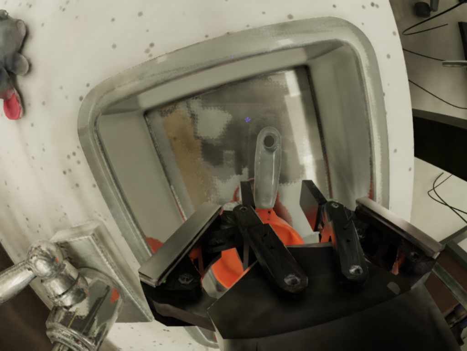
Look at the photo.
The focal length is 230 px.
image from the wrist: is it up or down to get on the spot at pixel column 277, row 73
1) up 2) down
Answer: 1)
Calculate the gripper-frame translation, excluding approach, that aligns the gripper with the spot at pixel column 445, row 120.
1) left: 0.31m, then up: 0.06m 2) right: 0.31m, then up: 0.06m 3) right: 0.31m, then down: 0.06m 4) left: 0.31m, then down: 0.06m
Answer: 2)
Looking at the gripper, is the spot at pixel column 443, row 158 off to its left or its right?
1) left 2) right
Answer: 2)
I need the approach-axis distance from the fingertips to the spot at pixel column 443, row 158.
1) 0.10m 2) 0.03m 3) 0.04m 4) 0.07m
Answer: 1)
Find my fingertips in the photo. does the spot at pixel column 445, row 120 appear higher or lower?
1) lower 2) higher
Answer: 2)
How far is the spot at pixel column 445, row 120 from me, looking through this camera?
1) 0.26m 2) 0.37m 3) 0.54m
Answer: 1)
